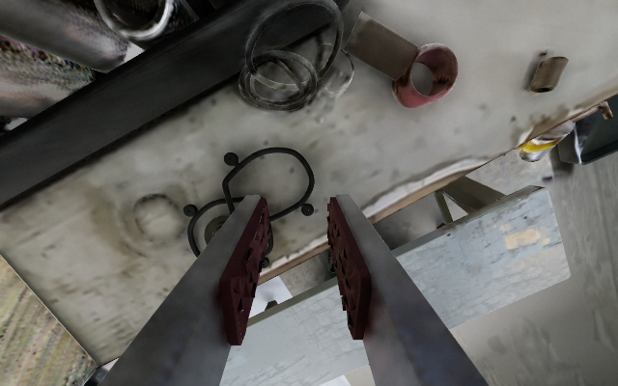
does the tool need to go right to center on the surface at x=593, y=20
Write 1 for yes and 0 for no.
1
my fingertips and the small metal spacer: how far apart?
~4.6 inches
What is the forward (approach-axis) distance from the jaw tips to the surface at x=558, y=94?
~1.1 inches
